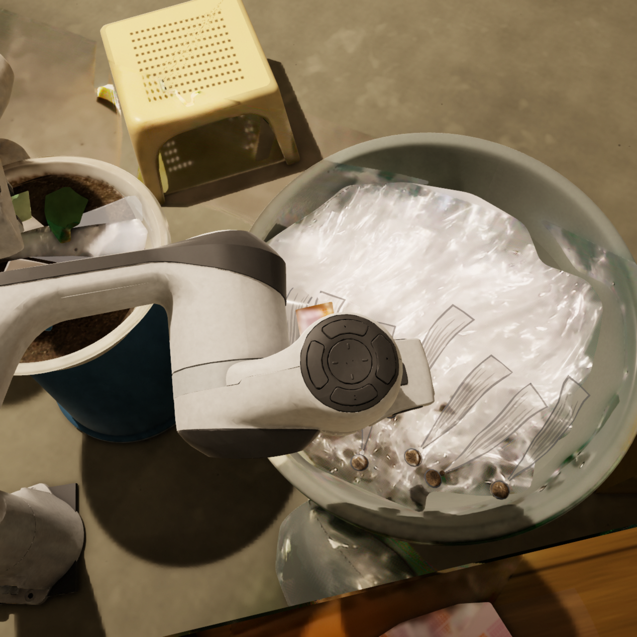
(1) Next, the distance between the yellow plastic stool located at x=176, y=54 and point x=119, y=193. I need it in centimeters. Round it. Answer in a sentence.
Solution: The Euclidean distance from the yellow plastic stool located at x=176, y=54 to point x=119, y=193 measures 46 centimeters.
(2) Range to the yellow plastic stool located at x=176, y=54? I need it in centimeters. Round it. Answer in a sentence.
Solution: In this image, the depth of the yellow plastic stool located at x=176, y=54 is roughly 121 centimeters.
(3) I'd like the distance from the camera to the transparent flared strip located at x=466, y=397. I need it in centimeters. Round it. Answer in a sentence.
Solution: From the viewpoint of this photo, the transparent flared strip located at x=466, y=397 is 86 centimeters away.
